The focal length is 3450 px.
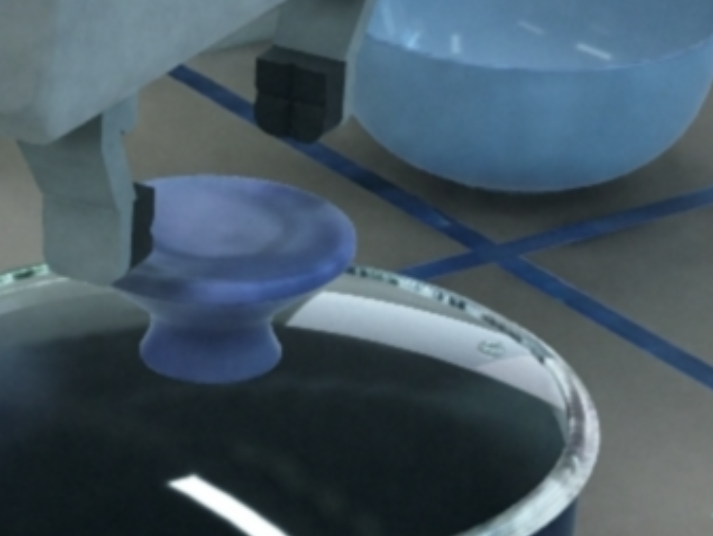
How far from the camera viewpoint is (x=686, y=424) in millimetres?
969

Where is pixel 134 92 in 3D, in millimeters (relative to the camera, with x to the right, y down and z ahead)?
(-43, -34, 661)

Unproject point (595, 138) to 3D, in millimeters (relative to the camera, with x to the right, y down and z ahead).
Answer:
(74, -40, 1072)

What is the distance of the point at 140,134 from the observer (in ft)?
3.76

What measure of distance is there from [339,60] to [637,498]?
0.687 ft

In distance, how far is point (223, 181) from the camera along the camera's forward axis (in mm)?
767

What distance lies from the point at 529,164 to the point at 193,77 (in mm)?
167

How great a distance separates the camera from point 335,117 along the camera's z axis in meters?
0.77

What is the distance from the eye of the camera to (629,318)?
1.03 m

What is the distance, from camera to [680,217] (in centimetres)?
110.3

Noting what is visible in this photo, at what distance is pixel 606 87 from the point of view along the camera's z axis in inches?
41.74

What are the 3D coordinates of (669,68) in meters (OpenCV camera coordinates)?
(0.097, -0.061, 1.069)

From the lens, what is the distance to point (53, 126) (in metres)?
0.63

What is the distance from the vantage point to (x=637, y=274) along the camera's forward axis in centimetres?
106.1

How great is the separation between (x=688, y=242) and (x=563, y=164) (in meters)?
0.05
